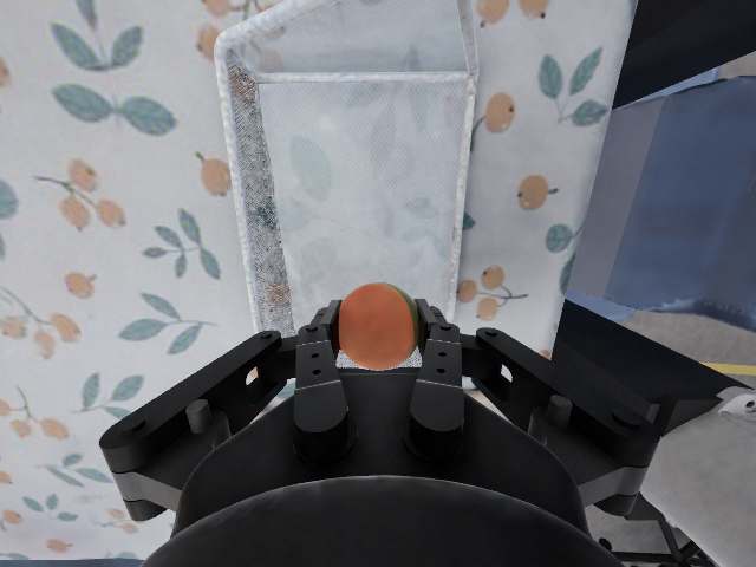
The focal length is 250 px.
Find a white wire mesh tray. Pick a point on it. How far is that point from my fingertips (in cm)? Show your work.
Where the fingertips would meet: pixel (378, 317), depth ≈ 15.3 cm
White wire mesh tray: pixel (373, 181), depth ≈ 18.8 cm
Forward = object depth − fingertip depth = 18.8 − 15.3 = 3.5 cm
Right of the fingertips ≈ -0.3 cm
Down from the fingertips ≈ -9.7 cm
Total distance = √(forward² + right² + down²) = √(3.5² + (-0.3)² + (-9.7)²) = 10.3 cm
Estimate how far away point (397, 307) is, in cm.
12.8
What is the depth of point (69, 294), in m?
0.213
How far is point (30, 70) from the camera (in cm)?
16.7
